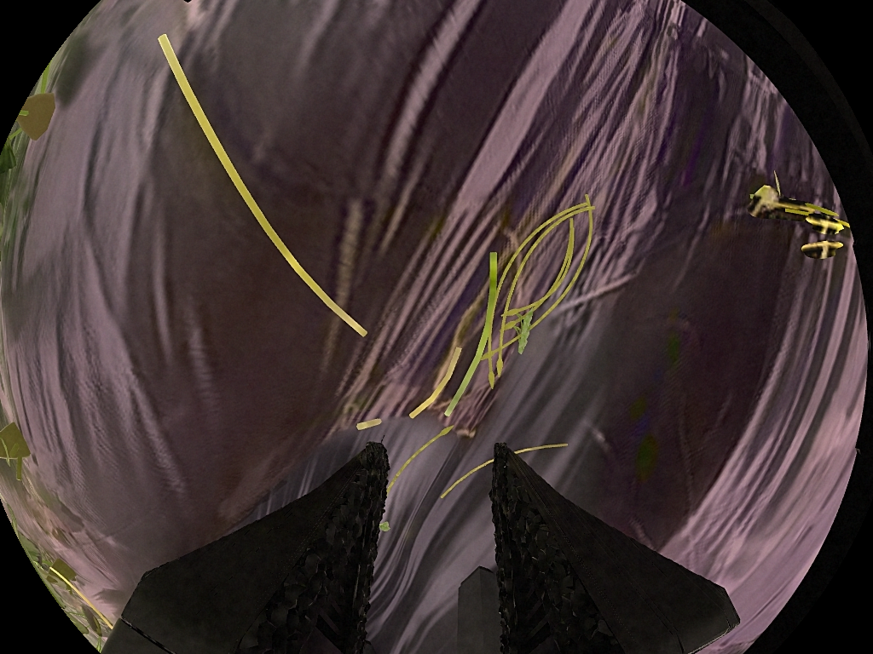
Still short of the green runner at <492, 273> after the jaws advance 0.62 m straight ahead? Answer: no
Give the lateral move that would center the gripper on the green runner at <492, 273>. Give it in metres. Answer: right by 0.053
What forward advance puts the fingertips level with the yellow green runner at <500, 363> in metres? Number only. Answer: 0.254
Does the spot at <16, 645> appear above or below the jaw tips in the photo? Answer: below
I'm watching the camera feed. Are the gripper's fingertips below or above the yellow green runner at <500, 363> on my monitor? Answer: below
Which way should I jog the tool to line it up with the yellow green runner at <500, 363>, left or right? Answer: right
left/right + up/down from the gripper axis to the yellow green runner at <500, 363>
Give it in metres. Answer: right by 0.065, then down by 0.097
